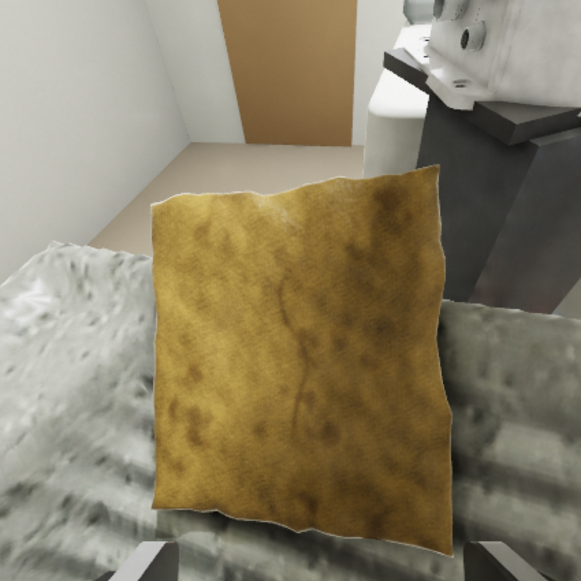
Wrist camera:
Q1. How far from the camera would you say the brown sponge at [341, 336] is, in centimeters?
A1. 11.6 cm

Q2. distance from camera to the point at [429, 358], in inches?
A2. 4.2 in

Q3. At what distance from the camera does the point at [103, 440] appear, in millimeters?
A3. 143 mm

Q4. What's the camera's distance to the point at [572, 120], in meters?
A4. 0.228 m

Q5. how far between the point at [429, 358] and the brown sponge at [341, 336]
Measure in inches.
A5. 1.2 in

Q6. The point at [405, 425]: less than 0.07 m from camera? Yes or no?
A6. no

